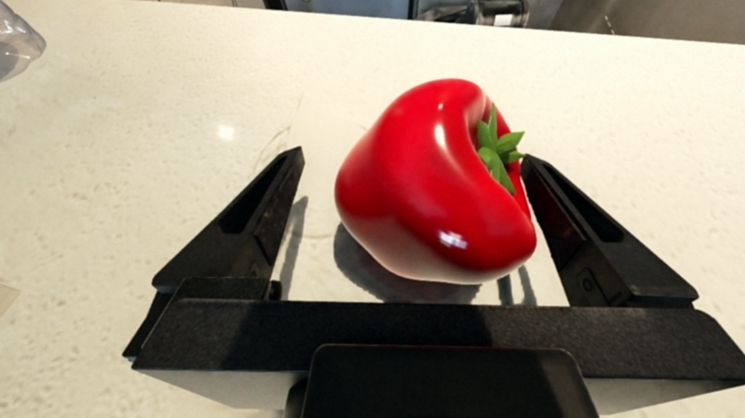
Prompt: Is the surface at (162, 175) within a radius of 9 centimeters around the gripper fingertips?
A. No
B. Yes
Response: A

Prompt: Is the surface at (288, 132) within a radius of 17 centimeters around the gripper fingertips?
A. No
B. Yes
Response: B

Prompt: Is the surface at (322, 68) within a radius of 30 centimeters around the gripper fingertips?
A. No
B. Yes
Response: B

